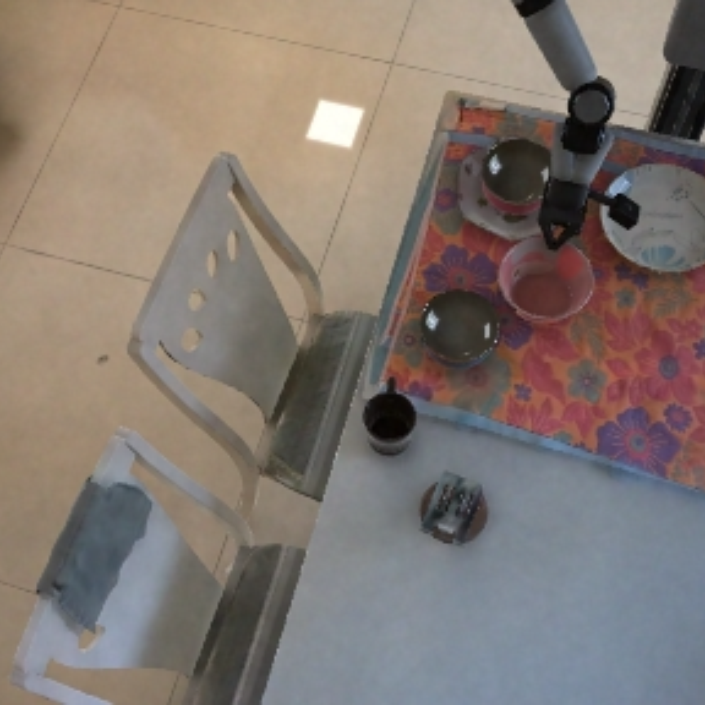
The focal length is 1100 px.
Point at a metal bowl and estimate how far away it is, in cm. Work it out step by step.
Position in the image: (461, 324)
Endpoints: (431, 300), (486, 355)
Apparent size = √((486 − 431)² + (355 − 300)²) = 78 px
Physical size ≈ 12.2 cm
Distance from the camera = focal length × physical size / apparent size = 1100 × 12.2 / 78 = 172.1 cm
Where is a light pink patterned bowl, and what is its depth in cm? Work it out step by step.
Position in the image: (547, 292)
Endpoints: (499, 280), (594, 280)
Apparent size = 594 − 499 = 95 px
Physical size ≈ 14.3 cm
Distance from the camera = focal length × physical size / apparent size = 1100 × 14.3 / 95 = 165.6 cm
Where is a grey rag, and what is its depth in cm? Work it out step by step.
Position in the image: (77, 561)
Endpoints: (63, 610), (127, 483)
Apparent size = √((127 − 63)² + (610 − 483)²) = 142 px
Physical size ≈ 19.4 cm
Distance from the camera = focal length × physical size / apparent size = 1100 × 19.4 / 142 = 150.3 cm
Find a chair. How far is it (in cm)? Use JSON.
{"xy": [280, 368], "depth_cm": 200.5}
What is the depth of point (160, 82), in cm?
293.2
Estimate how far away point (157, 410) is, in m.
2.542
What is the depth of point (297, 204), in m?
2.745
